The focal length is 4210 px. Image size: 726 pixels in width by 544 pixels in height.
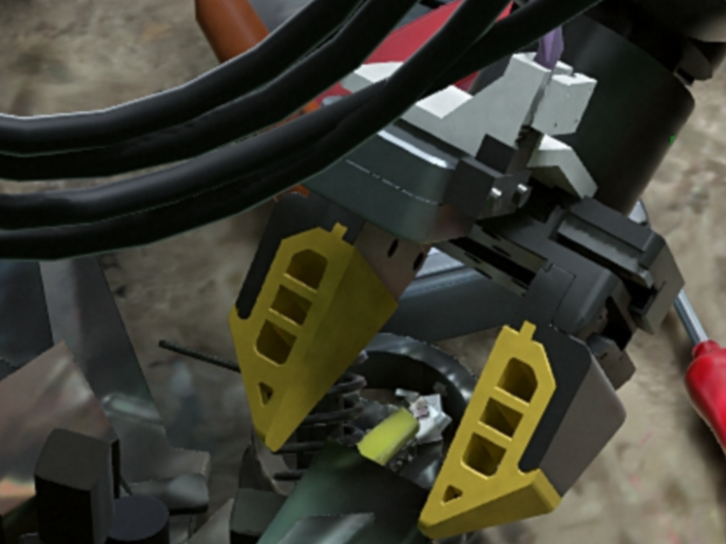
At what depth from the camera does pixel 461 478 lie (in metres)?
1.14

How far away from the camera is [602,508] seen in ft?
4.56

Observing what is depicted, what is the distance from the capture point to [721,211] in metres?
1.47

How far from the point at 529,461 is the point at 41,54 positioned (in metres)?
0.42

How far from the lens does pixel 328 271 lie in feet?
3.79

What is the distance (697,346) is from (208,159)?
0.76m

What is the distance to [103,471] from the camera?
1149 mm

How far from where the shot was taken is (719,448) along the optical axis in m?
1.40

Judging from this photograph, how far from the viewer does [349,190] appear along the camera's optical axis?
108.8 centimetres

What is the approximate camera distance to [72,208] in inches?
25.68

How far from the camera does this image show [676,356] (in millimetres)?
1427

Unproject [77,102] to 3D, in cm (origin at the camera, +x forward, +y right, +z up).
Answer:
(149.1, -10.1, 6.0)

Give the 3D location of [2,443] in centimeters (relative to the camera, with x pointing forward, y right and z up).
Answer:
(127.3, -10.9, -5.2)

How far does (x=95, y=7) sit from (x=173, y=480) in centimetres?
21.8

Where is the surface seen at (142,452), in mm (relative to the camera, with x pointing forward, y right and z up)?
(1387, -73, -60)

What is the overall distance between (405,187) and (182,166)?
422 mm

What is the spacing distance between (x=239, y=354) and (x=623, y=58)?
13.4cm
